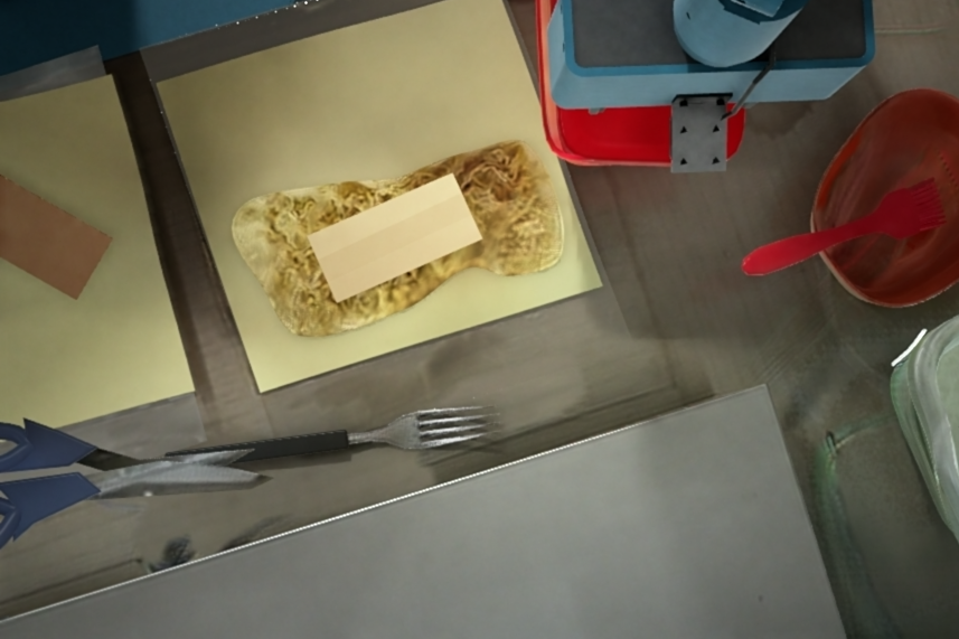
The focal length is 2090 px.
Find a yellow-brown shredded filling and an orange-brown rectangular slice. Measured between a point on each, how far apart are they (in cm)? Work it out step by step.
Yellow-brown shredded filling: pixel (501, 208), depth ≈ 135.3 cm
Orange-brown rectangular slice: pixel (41, 231), depth ≈ 132.9 cm
Offset in the image plane ≈ 29.2 cm
Depth offset = 135.3 − 132.9 = 2.4 cm
Distance = √(offset in the image plane² + depth offset²) = √(29.2² + 2.4²) = 29.3 cm
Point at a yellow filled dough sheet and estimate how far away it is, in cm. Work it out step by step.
Pixel: (290, 94)
Edge pixels: (330, 31), (428, 340)
Span in pixels = √((428 − 330)² + (340 − 31)²) = 324 px
Physical span ≈ 21.1 cm
Distance from the camera = focal length × physical span / span in pixels = 2090 × 21.1 / 324 = 136.1 cm
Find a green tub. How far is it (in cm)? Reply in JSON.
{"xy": [911, 382], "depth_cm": 121.3}
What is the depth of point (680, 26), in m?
0.915
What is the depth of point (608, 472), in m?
1.188
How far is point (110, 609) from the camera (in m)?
1.152
